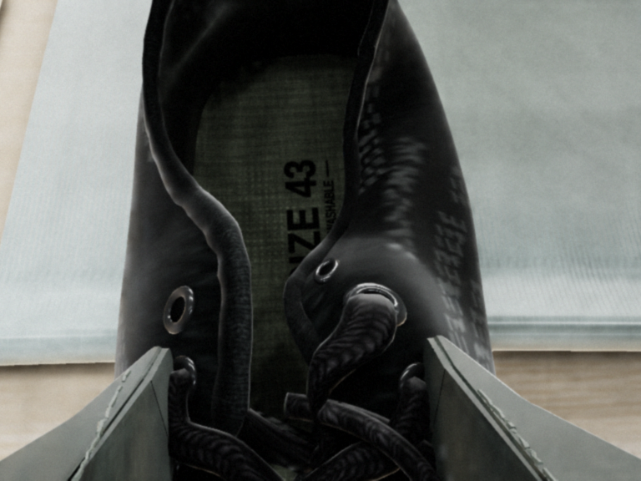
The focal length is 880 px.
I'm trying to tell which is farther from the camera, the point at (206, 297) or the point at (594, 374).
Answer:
point at (594, 374)
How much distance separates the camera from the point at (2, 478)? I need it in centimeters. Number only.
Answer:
9.0
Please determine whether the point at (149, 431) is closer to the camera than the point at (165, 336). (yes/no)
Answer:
Yes.
